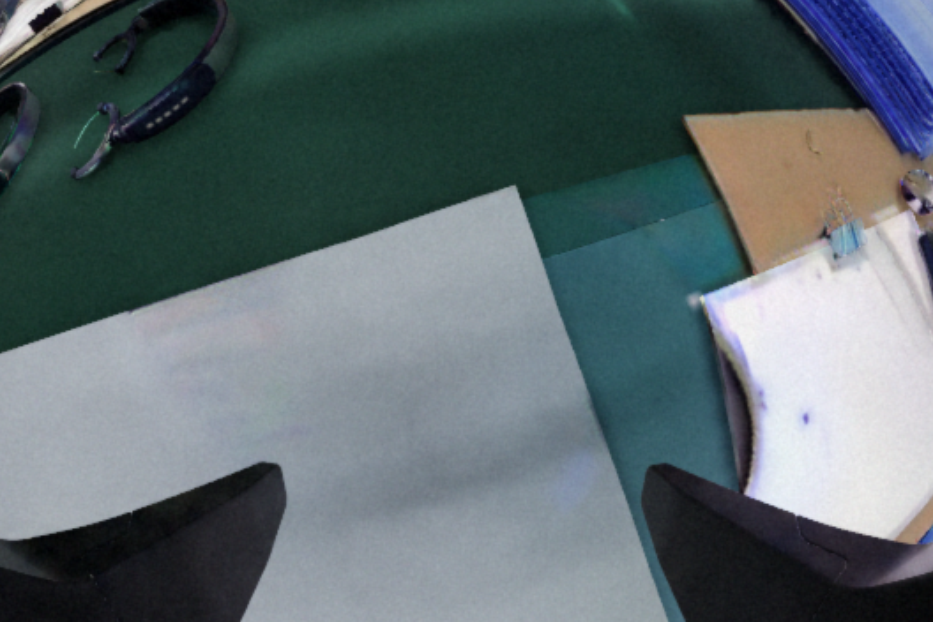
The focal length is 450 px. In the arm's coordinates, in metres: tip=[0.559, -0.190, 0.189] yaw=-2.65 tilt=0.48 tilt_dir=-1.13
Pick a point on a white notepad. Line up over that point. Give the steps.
White notepad: at (803, 428)
Where the gripper would land: (457, 459)
Offset right in the image ≈ 0.200 m
Offset up in the image ≈ -0.005 m, after correcting for the viewing angle (in raw pixels, the point is above the landing spot)
Image right, in the arm's axes = (cos(yaw), sin(yaw)) = (cos(-2.65), sin(-2.65)) = (-0.882, -0.472)
Image up, in the arm's axes = (-sin(yaw), cos(yaw)) = (0.472, -0.882)
Move = offset right * image right + offset up * image up = 0.200 * (-0.882, -0.472) + (-0.005) * (0.472, -0.882) = (-0.179, -0.090) m
Target = tip + move = (0.559, -0.190) + (-0.179, -0.090) = (0.380, -0.280) m
Length of the move = sqrt((-0.179)^2 + (-0.090)^2) = 0.200 m
Lined up already (within 0.02 m)? 0.200 >= 0.02, so no
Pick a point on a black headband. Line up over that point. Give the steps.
Black headband: at (152, 115)
Where the gripper would land: (457, 459)
Offset right in the image ≈ -0.232 m
Offset up in the image ≈ 0.214 m
Image right, in the arm's axes = (cos(yaw), sin(yaw)) = (cos(-2.65), sin(-2.65)) = (-0.882, -0.472)
Image up, in the arm's axes = (-sin(yaw), cos(yaw)) = (0.472, -0.882)
Move = offset right * image right + offset up * image up = -0.232 * (-0.882, -0.472) + 0.214 * (0.472, -0.882) = (0.306, -0.079) m
Target = tip + move = (0.559, -0.190) + (0.306, -0.079) = (0.865, -0.269) m
Length of the move = sqrt(0.306^2 + (-0.079)^2) = 0.316 m
Lined up already (within 0.02 m)? 0.316 >= 0.02, so no
